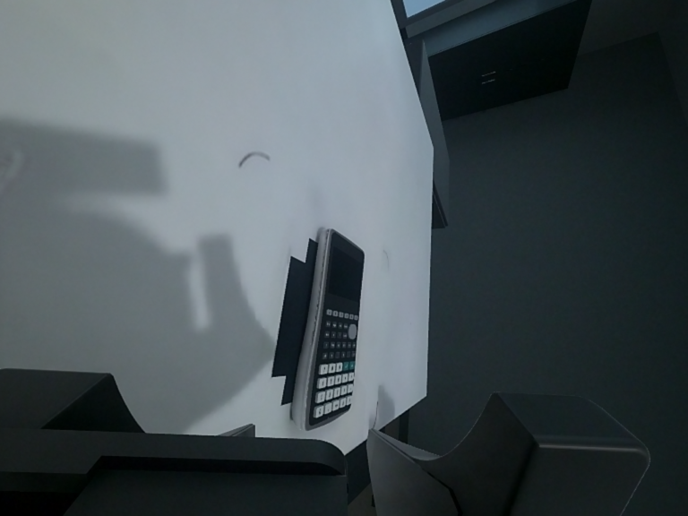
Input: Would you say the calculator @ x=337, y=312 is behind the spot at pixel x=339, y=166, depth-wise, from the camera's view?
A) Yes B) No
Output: B)
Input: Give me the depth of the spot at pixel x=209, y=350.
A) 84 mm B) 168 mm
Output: B)
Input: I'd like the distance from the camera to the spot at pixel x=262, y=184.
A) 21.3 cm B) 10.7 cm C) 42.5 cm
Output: A)
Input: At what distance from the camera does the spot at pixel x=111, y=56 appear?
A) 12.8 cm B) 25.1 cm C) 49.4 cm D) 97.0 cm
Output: A)
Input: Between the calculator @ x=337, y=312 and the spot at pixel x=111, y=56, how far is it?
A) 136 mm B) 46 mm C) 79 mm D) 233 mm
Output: D)
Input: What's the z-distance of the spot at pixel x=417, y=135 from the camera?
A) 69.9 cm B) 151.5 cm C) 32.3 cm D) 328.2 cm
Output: A)
